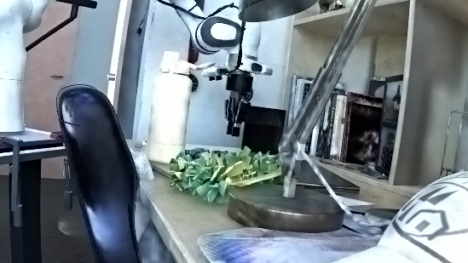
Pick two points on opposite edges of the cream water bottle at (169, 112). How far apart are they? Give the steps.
Real span ≈ 20.7 cm
Edge pixels: (163, 163), (174, 72)
Apparent span = √((174 - 163)² + (163 - 72)²) = 92 px
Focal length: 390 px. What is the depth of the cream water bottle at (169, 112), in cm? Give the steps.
Depth = focal length · real span / apparent span = 390 · 20.7 / 92 = 87.8 cm
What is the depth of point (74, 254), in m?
1.922
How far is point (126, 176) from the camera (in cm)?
46.0
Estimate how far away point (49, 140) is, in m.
0.942
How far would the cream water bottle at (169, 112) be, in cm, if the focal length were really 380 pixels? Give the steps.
Depth = focal length · real span / apparent span = 380 · 20.7 / 92 = 85.5 cm
